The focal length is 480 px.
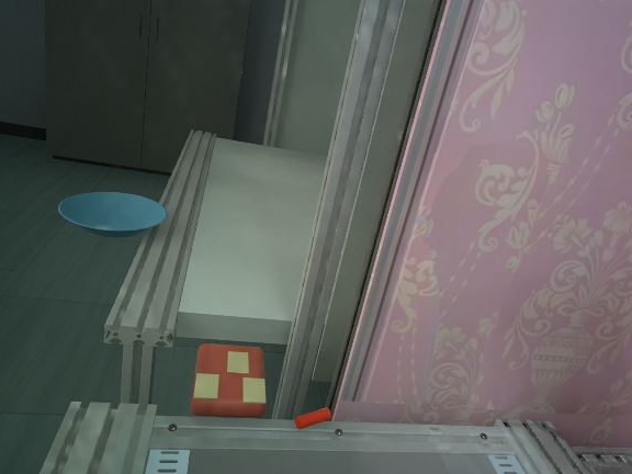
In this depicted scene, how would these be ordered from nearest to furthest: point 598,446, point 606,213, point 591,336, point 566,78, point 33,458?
point 566,78 < point 606,213 < point 591,336 < point 598,446 < point 33,458

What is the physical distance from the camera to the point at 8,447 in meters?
1.323

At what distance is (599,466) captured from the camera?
0.590 metres

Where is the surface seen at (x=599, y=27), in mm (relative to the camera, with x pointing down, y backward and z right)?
(-200, -450, 271)

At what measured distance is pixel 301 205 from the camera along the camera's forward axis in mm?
1260

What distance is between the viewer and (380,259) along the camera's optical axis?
0.520 metres

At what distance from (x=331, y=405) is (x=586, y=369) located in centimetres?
34.1

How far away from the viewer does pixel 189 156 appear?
4.770 ft

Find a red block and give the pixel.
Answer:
(216,375)

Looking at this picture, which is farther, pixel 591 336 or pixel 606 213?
pixel 591 336

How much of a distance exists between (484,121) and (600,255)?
0.759 ft

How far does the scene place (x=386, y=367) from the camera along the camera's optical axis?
582 mm

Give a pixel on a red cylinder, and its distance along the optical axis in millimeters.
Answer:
[316,416], 558 millimeters

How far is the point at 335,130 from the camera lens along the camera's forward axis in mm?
619

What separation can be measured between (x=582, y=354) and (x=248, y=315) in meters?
0.471

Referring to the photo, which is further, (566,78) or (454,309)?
(454,309)

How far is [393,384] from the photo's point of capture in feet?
1.950

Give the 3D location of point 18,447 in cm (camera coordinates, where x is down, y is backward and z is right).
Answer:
(56.4, -132.8, -79.8)

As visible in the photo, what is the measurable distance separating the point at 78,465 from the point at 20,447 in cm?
109.1
